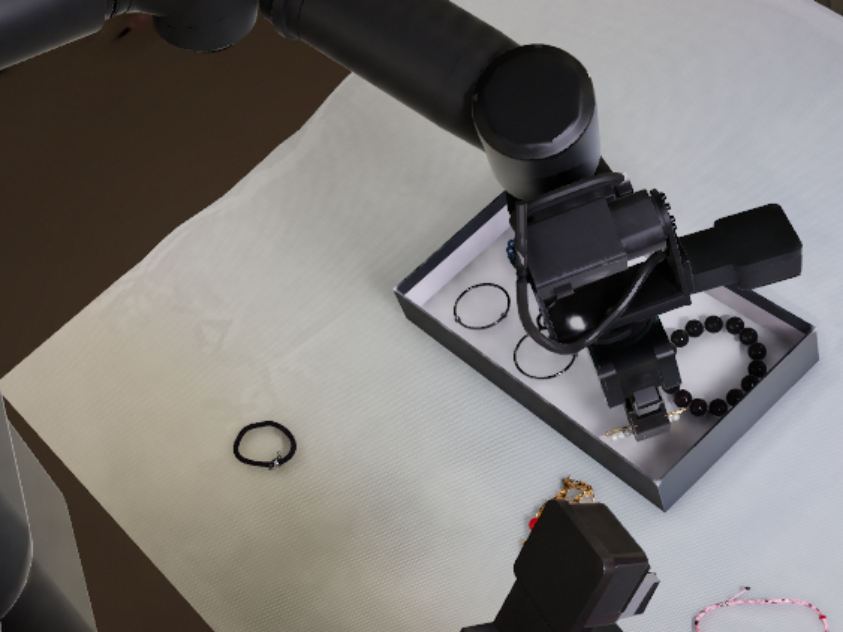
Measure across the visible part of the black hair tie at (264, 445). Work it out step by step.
Actual span ≈ 4.2 cm
Edges: (259, 466), (271, 421)
Span in the image = √((271 − 259)² + (466 − 421)²) = 47 px
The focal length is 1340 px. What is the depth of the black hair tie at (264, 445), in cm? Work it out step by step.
Distance = focal length × actual span ÷ span in the image = 1340 × 4.2 ÷ 47 = 119.7 cm
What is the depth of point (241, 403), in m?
1.20
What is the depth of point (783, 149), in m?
1.18
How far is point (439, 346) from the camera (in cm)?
116.7
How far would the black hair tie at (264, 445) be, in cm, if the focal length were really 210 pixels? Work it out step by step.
Distance = focal length × actual span ÷ span in the image = 210 × 4.2 ÷ 47 = 18.8 cm
